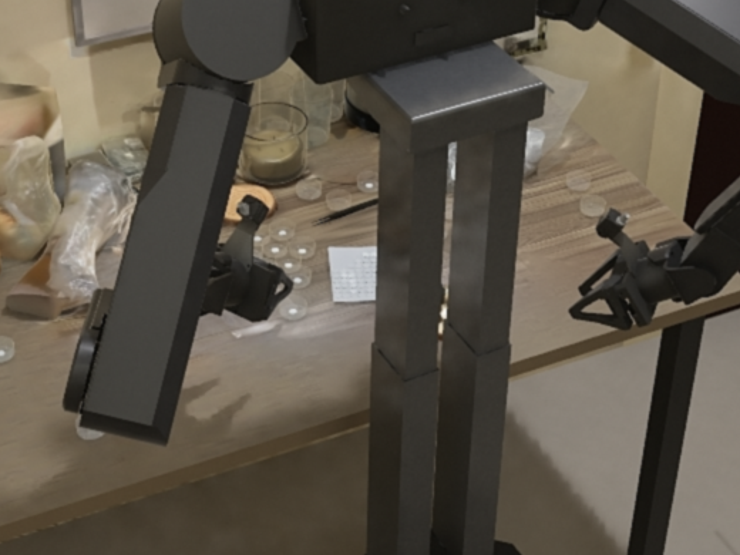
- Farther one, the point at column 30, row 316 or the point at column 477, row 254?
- The point at column 30, row 316 is more distant.
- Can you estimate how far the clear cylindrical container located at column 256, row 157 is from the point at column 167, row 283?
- I get 3.0 feet.
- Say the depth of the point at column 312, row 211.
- Roughly 8.1 feet from the viewpoint.
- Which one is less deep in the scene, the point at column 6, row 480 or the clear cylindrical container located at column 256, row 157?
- The point at column 6, row 480 is closer.
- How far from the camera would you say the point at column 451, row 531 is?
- It's 6.9 feet away.
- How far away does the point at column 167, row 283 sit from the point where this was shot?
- Close to 5.2 feet.
